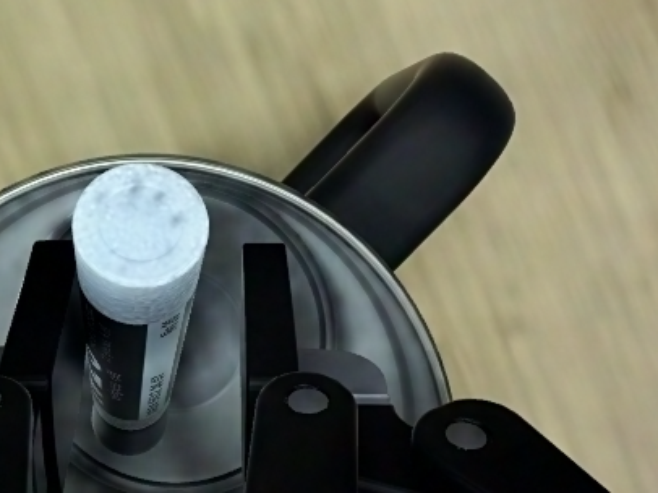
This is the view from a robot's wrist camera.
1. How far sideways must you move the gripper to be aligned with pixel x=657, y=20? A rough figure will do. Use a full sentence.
For the fingers to line up with pixel x=657, y=20, the hand should shift 12 centimetres right.
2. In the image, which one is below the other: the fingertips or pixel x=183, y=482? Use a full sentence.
Pixel x=183, y=482 appears below the fingertips in the image.
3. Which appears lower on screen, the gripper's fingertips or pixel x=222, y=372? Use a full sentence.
In the image, pixel x=222, y=372 appears lower than the gripper's fingertips.
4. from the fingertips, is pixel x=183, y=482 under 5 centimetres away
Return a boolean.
False
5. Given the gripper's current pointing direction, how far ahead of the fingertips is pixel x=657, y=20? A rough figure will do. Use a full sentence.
Depth-wise, along the approach, pixel x=657, y=20 lies in front of the fingers by 10 centimetres.
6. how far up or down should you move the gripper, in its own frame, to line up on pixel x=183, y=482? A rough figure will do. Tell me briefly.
The gripper should go 9 centimetres down.
